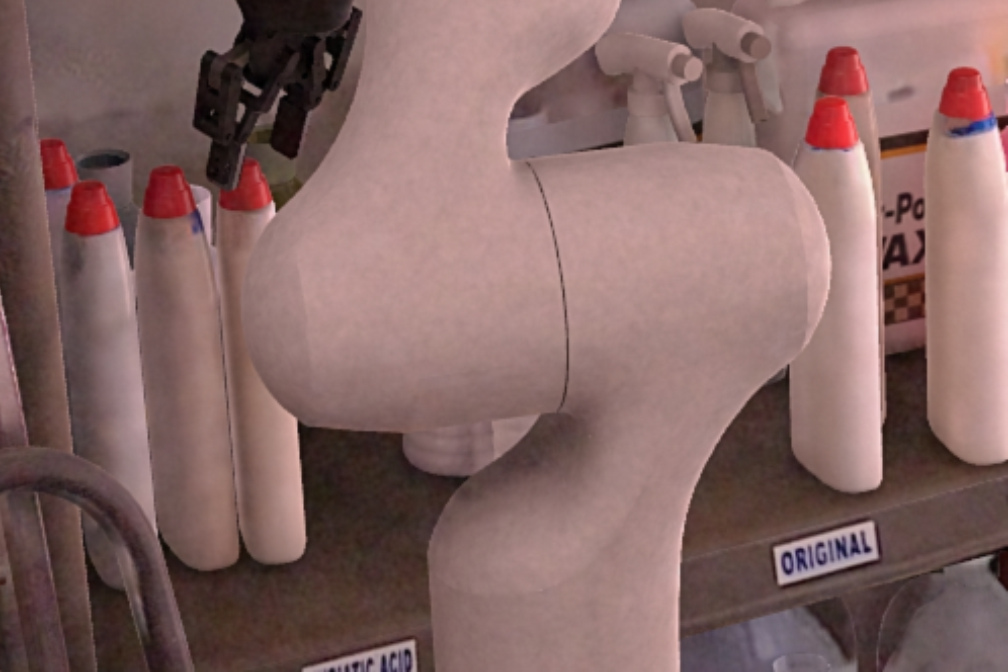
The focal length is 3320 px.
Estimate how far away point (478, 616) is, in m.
1.44
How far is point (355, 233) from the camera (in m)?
1.39
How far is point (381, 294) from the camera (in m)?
1.38
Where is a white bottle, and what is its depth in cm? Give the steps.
Pixel: (169, 294)
Edge pixels: (169, 219), (201, 570)
Apparent size = sqrt((201 - 169)^2 + (570 - 219)^2) = 352 px
True size: about 23.9 cm
Depth = focal length * true size / apparent size = 3320 * 23.9 / 352 = 225.4 cm
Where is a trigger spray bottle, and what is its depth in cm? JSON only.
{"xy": [733, 59], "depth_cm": 233.9}
